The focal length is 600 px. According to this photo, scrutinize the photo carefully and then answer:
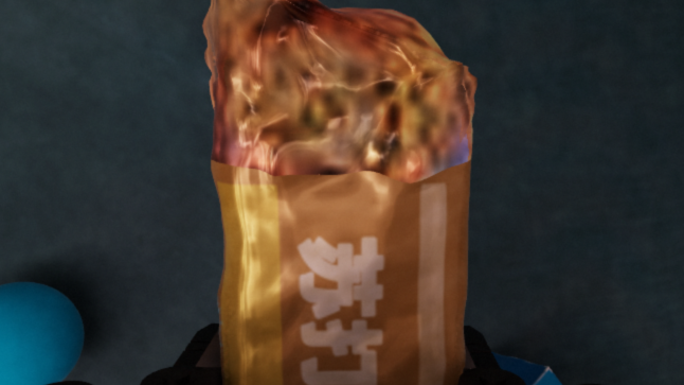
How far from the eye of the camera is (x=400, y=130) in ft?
0.330

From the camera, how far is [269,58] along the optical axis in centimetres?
9.8

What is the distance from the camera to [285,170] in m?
0.102

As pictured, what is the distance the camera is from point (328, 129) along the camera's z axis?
0.332ft

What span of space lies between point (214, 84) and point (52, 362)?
197 mm

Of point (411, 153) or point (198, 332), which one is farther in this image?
point (198, 332)

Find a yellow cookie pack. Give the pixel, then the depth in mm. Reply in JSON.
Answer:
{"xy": [330, 89], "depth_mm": 101}

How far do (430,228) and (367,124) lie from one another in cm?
2.1

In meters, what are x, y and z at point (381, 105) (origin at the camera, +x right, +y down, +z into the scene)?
(0.007, -0.015, 0.101)

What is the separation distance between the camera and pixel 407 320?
0.355 feet

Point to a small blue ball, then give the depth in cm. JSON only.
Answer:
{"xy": [5, 343], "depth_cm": 24.3}

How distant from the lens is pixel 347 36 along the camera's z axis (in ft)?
0.324

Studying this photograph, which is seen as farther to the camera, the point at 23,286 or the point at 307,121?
the point at 23,286

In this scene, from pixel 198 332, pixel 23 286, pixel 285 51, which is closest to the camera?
pixel 285 51

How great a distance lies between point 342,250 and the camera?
0.345 ft

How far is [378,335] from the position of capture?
0.355 feet

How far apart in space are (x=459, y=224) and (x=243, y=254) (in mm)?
39

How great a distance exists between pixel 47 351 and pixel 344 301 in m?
0.193

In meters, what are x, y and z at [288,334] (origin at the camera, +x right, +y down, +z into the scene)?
(-0.010, 0.026, 0.108)
